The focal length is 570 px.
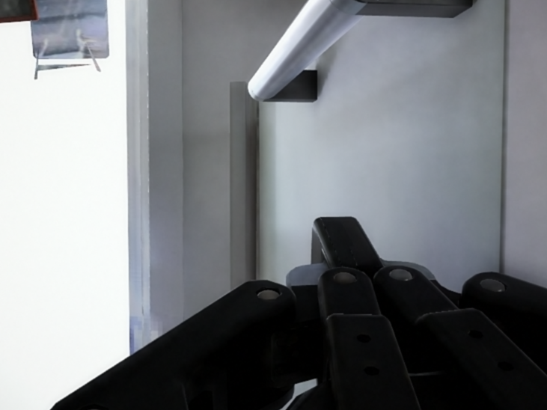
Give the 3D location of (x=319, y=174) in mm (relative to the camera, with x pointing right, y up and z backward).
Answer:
(24, 16, -303)

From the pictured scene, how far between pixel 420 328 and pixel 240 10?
845 mm

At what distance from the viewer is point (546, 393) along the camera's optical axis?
8.6 centimetres

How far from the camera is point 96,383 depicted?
0.092 metres

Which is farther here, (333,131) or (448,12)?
(333,131)

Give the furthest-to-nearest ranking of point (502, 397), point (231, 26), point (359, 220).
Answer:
point (231, 26) > point (359, 220) > point (502, 397)

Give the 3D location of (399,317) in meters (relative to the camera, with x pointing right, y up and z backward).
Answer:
(0.025, -0.023, -0.117)

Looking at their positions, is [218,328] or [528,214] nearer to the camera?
[218,328]

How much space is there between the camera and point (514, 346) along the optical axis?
97 millimetres

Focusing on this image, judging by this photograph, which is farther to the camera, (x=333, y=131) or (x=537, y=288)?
(x=333, y=131)

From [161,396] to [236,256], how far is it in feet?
1.397

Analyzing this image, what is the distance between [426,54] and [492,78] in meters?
0.039

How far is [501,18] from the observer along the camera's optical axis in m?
0.137

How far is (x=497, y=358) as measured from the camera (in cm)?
9.5

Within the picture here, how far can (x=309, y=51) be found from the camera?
0.197 metres

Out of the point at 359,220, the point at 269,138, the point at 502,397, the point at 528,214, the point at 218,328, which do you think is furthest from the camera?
the point at 269,138

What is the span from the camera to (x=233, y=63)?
0.888m

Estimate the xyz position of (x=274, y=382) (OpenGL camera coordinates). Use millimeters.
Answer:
(0, -39, -123)

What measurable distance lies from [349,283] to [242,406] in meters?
0.035

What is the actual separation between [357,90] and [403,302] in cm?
14.1

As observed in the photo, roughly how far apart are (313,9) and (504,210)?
0.259 feet

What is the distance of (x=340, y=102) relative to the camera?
0.868 feet

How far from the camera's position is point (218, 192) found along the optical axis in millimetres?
900
